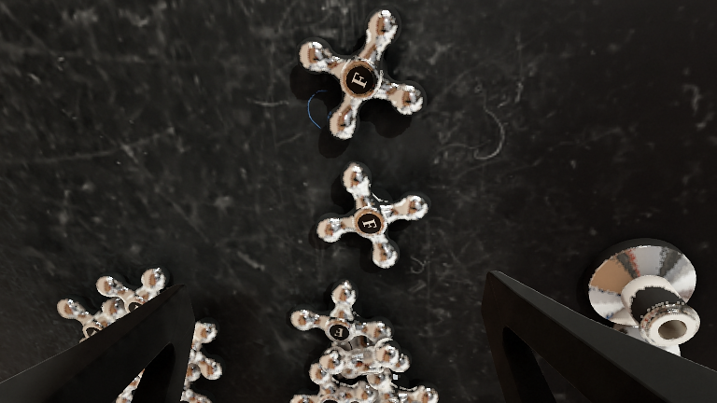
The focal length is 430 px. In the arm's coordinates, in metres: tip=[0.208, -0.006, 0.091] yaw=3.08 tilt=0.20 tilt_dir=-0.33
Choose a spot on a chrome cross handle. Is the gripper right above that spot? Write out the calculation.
Chrome cross handle: pixel (354, 71)
Going straight down, the gripper lands at: (382, 138)
Offset right in the image: about -0.012 m
Offset up in the image: about 0.040 m
Image right, in the arm's axes = (cos(yaw), sin(yaw)) = (cos(3.08), sin(3.08)) = (-0.998, 0.062)
Image up, in the arm's axes = (-sin(yaw), cos(yaw)) = (-0.062, -0.998)
Move = offset right * image right + offset up * image up = -0.012 * (-0.998, 0.062) + 0.040 * (-0.062, -0.998) = (0.009, -0.041) m
New position = tip + move = (0.208, -0.006) + (0.009, -0.041) = (0.217, -0.047) m
Distance to move = sqrt(0.009^2 + (-0.041)^2) = 0.042 m
Lined up (within 0.02 m)? 0.042 >= 0.02, so no
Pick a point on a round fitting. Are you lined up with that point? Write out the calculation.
Round fitting: pixel (618, 289)
Going straight down, the gripper lands at: (382, 138)
Offset right in the image: about 0.136 m
Offset up in the image: about -0.079 m
Image right, in the arm's axes = (cos(yaw), sin(yaw)) = (cos(3.08), sin(3.08)) = (-0.998, 0.062)
Image up, in the arm's axes = (-sin(yaw), cos(yaw)) = (-0.062, -0.998)
Move = offset right * image right + offset up * image up = 0.136 * (-0.998, 0.062) + (-0.079) * (-0.062, -0.998) = (-0.131, 0.087) m
New position = tip + move = (0.208, -0.006) + (-0.131, 0.087) = (0.077, 0.081) m
Distance to move = sqrt((-0.131)^2 + 0.087^2) = 0.157 m
Lined up (within 0.02 m)? 0.157 >= 0.02, so no
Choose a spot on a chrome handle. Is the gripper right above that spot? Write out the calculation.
Chrome handle: pixel (340, 329)
Going straight down, the gripper lands at: (382, 138)
Offset right in the image: about -0.022 m
Offset up in the image: about -0.116 m
Image right, in the arm's axes = (cos(yaw), sin(yaw)) = (cos(3.08), sin(3.08)) = (-0.998, 0.062)
Image up, in the arm's axes = (-sin(yaw), cos(yaw)) = (-0.062, -0.998)
Move = offset right * image right + offset up * image up = -0.022 * (-0.998, 0.062) + (-0.116) * (-0.062, -0.998) = (0.029, 0.114) m
New position = tip + move = (0.208, -0.006) + (0.029, 0.114) = (0.237, 0.108) m
Distance to move = sqrt(0.029^2 + 0.114^2) = 0.118 m
Lined up (within 0.02 m)? 0.118 >= 0.02, so no
